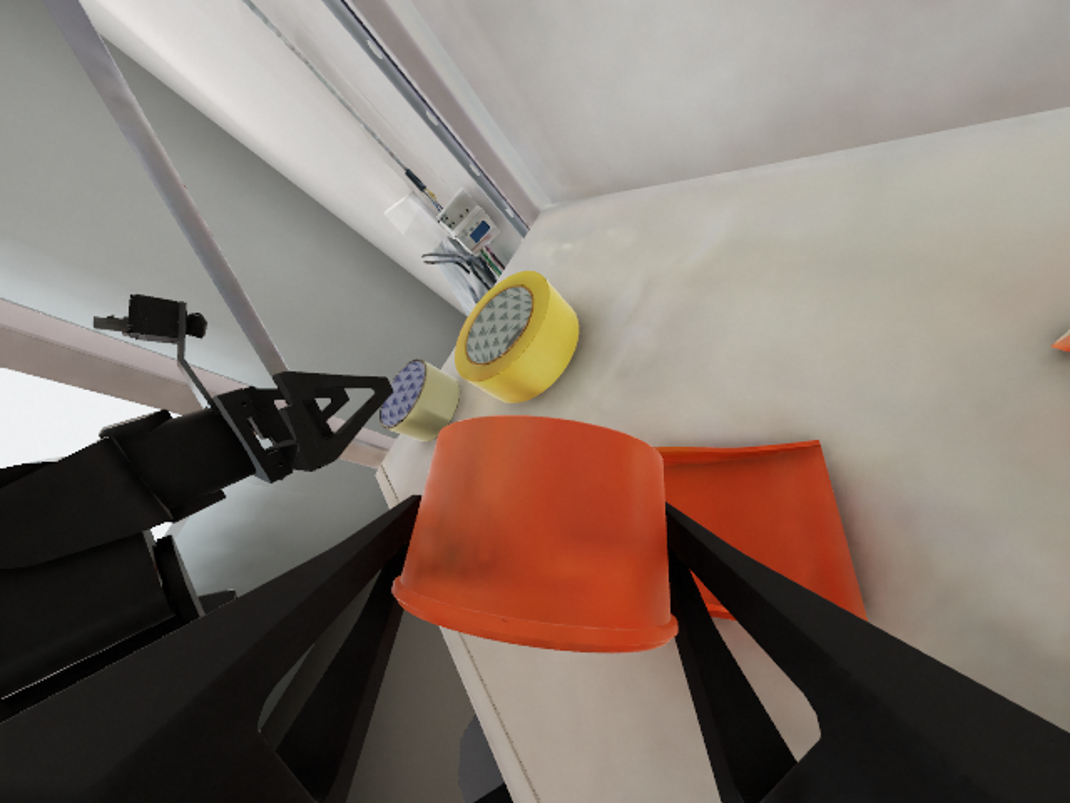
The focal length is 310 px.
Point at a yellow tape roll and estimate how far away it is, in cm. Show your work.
Location: (545, 358)
Edges: (473, 384), (561, 296)
Apparent size = sqrt((561 - 473)^2 + (384 - 296)^2) = 124 px
Actual size ≈ 10.2 cm
Depth = focal length * actual size / apparent size = 310 * 10.2 / 124 = 25.5 cm
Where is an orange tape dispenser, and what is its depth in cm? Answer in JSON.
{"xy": [549, 501], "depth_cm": 6.5}
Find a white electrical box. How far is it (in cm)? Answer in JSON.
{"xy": [465, 218], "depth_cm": 52.2}
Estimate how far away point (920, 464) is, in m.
0.119
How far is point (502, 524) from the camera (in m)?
0.064
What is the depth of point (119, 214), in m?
1.022
